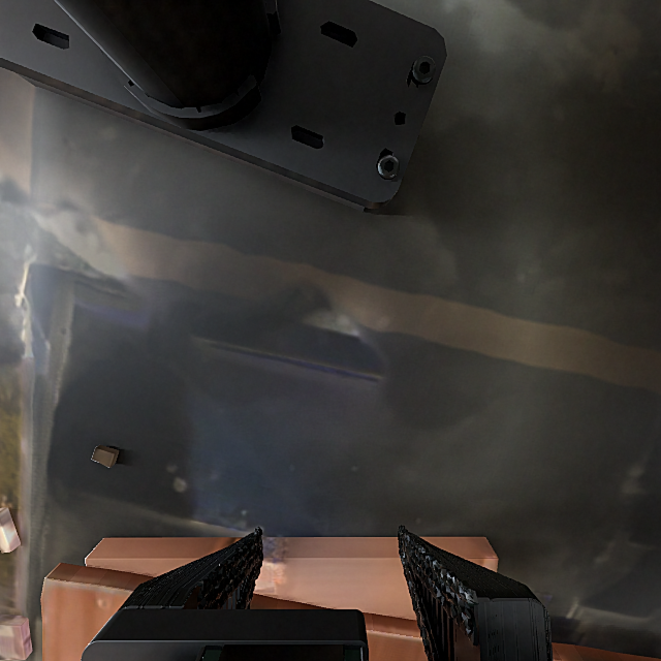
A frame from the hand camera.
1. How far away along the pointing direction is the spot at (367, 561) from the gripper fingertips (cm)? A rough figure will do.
2 cm
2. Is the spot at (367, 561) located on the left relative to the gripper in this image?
no
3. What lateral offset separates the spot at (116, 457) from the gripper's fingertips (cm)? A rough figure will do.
left: 14 cm
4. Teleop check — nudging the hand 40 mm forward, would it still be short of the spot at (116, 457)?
no
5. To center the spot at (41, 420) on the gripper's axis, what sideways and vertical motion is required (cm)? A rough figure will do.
left: 18 cm; up: 6 cm
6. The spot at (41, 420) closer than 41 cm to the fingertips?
yes
